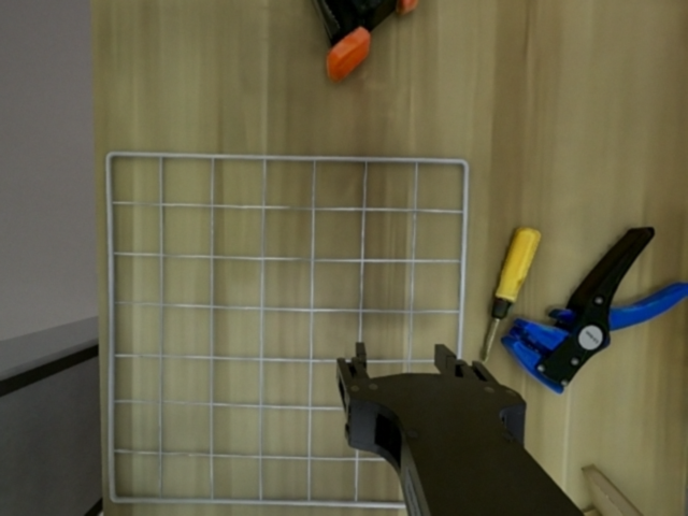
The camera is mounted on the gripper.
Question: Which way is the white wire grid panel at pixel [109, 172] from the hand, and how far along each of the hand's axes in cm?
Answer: left: 27.0 centimetres; up: 15.8 centimetres; forward: 3.9 centimetres

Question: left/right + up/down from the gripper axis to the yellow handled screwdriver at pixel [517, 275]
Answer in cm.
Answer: right: 11.5 centimetres; up: 6.1 centimetres

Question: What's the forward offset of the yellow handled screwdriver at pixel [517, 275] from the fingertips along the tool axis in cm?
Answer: 3.1 centimetres

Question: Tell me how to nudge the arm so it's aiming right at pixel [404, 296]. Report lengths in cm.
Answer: right: 1.5 centimetres; up: 3.8 centimetres

